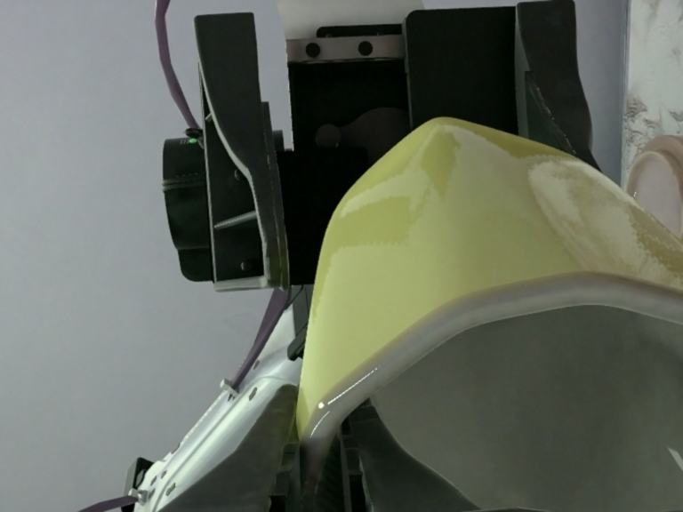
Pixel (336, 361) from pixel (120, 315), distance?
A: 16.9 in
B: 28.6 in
B: 28.6 in
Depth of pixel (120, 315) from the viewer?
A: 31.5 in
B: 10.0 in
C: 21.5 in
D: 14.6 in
A: 31.5 in
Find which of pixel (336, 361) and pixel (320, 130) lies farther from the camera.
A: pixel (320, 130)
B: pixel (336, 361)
A: pixel (320, 130)
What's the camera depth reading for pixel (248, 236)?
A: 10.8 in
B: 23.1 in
A: 10.8 in
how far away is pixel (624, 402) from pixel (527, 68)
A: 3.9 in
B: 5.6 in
B: 5.6 in
